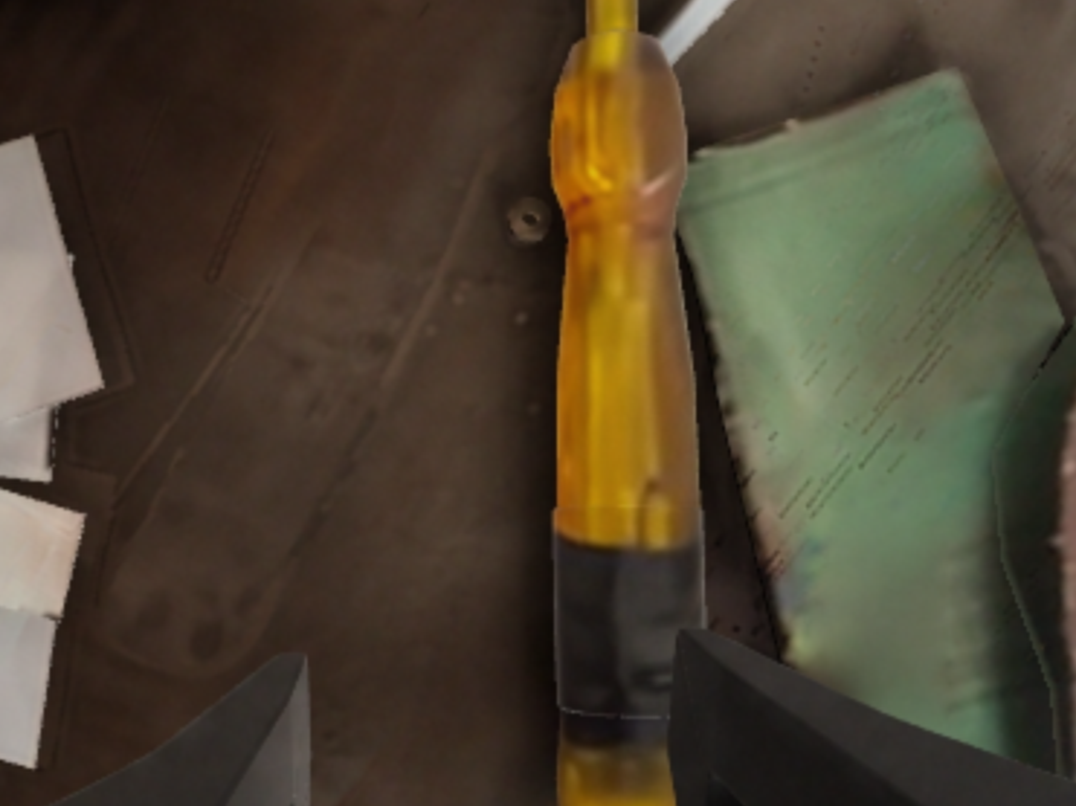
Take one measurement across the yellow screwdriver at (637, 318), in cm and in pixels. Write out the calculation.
Real size ≈ 1.5 cm
Endpoints: (562, 319), (683, 318)
Size in pixels = √((683 - 562)² + (319 - 318)²) = 121 px
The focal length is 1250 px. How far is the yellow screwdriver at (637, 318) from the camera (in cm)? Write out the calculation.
Distance = focal length · real size / size in pixels = 1250 · 1.5 / 121 = 15.5 cm
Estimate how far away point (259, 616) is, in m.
0.162
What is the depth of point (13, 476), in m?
0.162
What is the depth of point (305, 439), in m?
0.165
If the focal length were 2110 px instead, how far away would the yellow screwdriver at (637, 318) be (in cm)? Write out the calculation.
Distance = focal length · real size / size in pixels = 2110 · 1.5 / 121 = 26.2 cm
